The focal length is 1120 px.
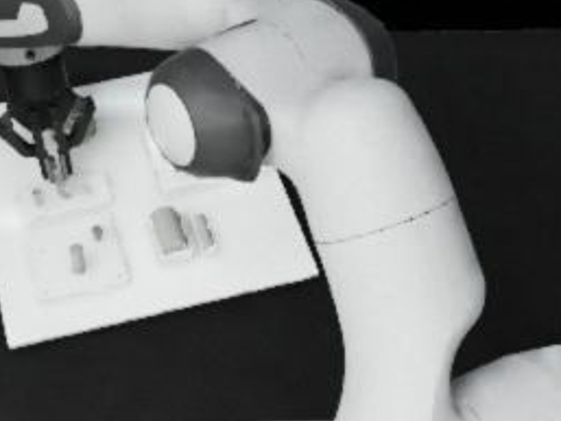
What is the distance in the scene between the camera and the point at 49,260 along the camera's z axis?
1347 millimetres

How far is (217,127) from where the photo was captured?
832 millimetres

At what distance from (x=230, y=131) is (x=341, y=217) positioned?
104 millimetres

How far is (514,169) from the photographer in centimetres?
149.1

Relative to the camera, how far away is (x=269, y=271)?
1366 millimetres

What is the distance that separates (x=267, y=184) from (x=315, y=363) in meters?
0.26

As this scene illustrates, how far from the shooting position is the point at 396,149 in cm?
80.9

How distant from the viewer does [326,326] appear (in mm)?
1332

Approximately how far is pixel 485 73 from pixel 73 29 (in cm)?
75.9

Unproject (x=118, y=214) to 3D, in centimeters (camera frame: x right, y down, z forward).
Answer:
(-20.5, 0.5, 140.4)

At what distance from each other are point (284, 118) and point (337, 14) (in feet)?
0.41

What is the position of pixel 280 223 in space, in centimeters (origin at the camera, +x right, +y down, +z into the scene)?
(-0.1, 1.6, 141.0)

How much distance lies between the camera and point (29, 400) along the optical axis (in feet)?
4.09

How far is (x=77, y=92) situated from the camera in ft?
5.00

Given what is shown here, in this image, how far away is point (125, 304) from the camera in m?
1.32

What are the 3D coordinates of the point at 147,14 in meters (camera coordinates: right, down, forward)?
(-0.112, -0.165, 0.933)
